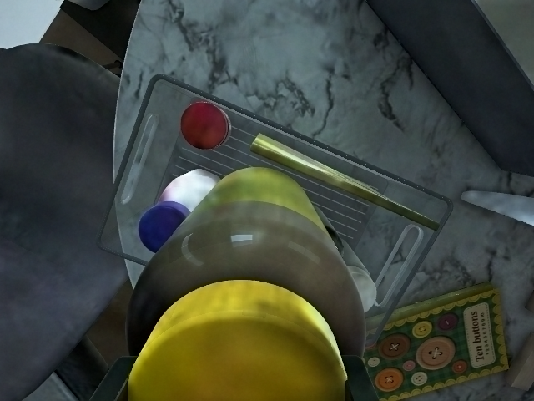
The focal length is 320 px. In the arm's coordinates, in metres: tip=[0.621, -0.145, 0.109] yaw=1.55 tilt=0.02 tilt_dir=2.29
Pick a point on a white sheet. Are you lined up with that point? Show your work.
White sheet: pixel (517, 205)
Going straight down, the gripper lands at: (255, 224)
Gap right in the picture: about 0.264 m
Gap up in the picture: about -0.007 m (as if seen from straight overhead; perspective puts the point's pixel above the landing spot)
Picture right, in the arm's axes = (cos(yaw), sin(yaw)) = (cos(1.55), sin(1.55)) = (0.021, 1.000)
Picture up, in the arm's axes = (-sin(yaw), cos(yaw)) = (-1.000, 0.021)
Move = gap right * picture right + gap up * picture up = 0.264 * (0.021, 1.000) + (-0.007) * (-1.000, 0.021) = (0.013, 0.264) m
Goal = tip + move = (0.621, -0.145) + (0.013, 0.264) = (0.634, 0.119) m
Distance to move = sqrt(0.013^2 + 0.264^2) = 0.264 m
Lined up (within 0.02 m)? 0.264 >= 0.02, so no
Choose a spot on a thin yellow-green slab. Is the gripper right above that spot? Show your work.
Thin yellow-green slab: pixel (371, 196)
Going straight down, the gripper lands at: (255, 224)
Gap right in the picture: about 0.079 m
Gap up in the picture: about 0.025 m
Picture right, in the arm's axes = (cos(yaw), sin(yaw)) = (cos(1.55), sin(1.55)) = (0.021, 1.000)
Picture up, in the arm's axes = (-sin(yaw), cos(yaw)) = (-1.000, 0.021)
Move = gap right * picture right + gap up * picture up = 0.079 * (0.021, 1.000) + 0.025 * (-1.000, 0.021) = (-0.023, 0.080) m
Goal = tip + move = (0.621, -0.145) + (-0.023, 0.080) = (0.598, -0.065) m
Distance to move = sqrt((-0.023)^2 + 0.080^2) = 0.083 m
Lined up (within 0.02 m)? 0.083 >= 0.02, so no
